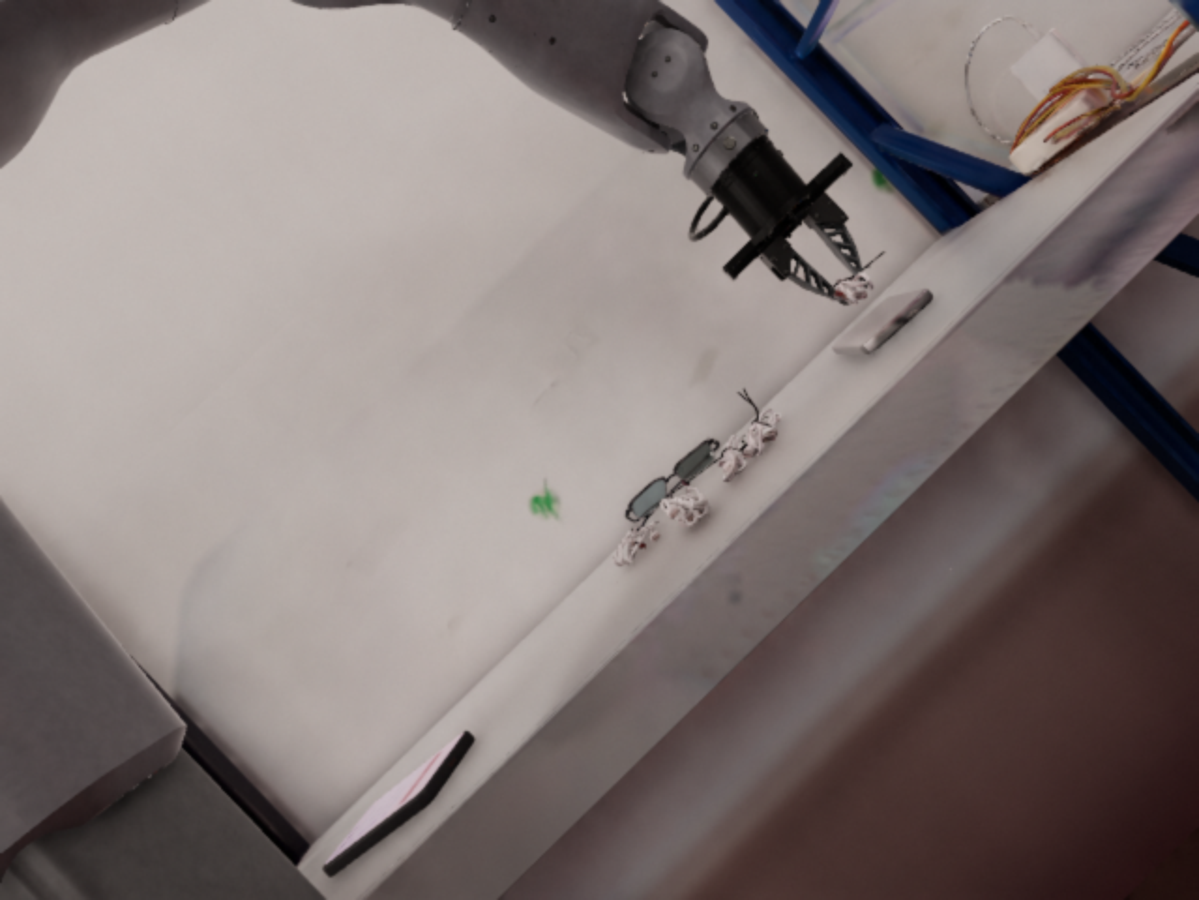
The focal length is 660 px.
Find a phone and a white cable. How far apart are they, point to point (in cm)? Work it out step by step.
Phone: pixel (909, 306), depth ≈ 54.4 cm
White cable: pixel (690, 522), depth ≈ 54.0 cm
Offset in the image plane ≈ 25.2 cm
Depth offset = 54.4 − 54.0 = 0.4 cm
Distance = √(offset in the image plane² + depth offset²) = √(25.2² + 0.4²) = 25.2 cm
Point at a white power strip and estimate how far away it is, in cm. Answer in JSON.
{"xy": [1057, 132], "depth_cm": 57.1}
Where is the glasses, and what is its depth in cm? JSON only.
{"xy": [645, 507], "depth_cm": 75.7}
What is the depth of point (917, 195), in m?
0.80
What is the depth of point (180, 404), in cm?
81.0
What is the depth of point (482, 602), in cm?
81.1
